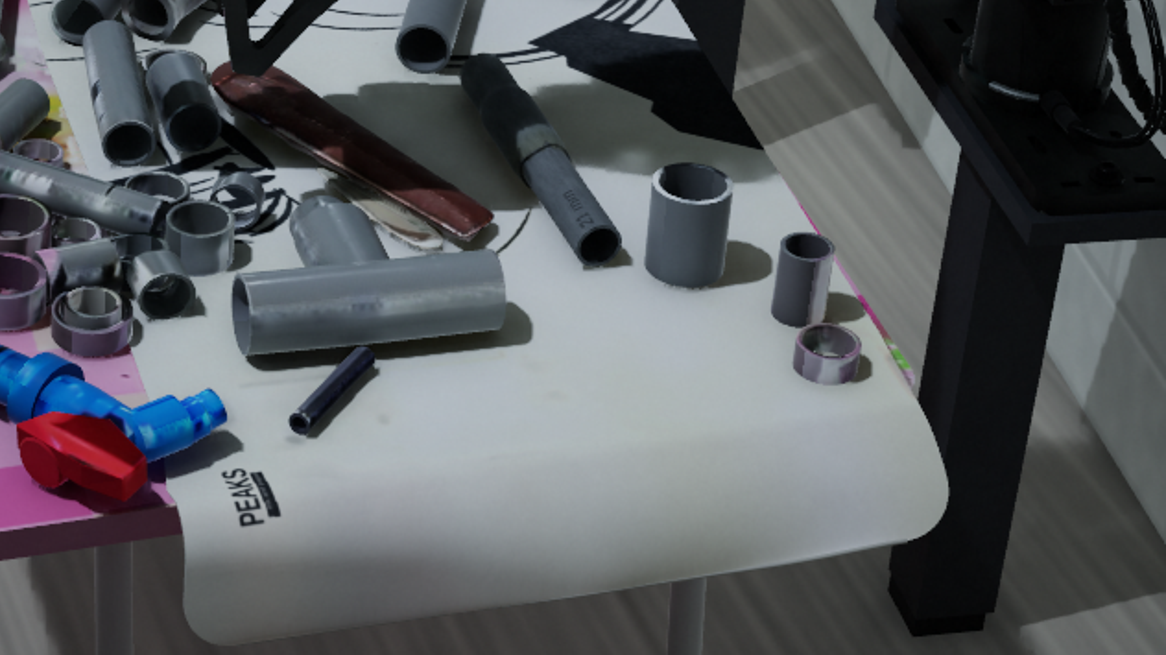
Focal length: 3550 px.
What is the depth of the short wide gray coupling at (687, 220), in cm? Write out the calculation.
Physical span ≈ 5.4 cm
Opposite edges: (681, 287), (694, 164)
Span in pixels = √((694 - 681)² + (287 - 164)²) = 124 px
Distance from the camera = focal length · physical span / span in pixels = 3550 · 5.4 / 124 = 154.6 cm
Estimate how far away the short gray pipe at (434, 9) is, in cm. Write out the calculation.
Physical span ≈ 2.6 cm
Opposite edges: (408, 1), (460, 18)
Span in pixels = √((460 - 408)² + (18 - 1)²) = 55 px
Distance from the camera = focal length · physical span / span in pixels = 3550 · 2.6 / 55 = 167.8 cm
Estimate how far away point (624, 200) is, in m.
1.58
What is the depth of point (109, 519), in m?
1.36
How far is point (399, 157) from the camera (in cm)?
157.5
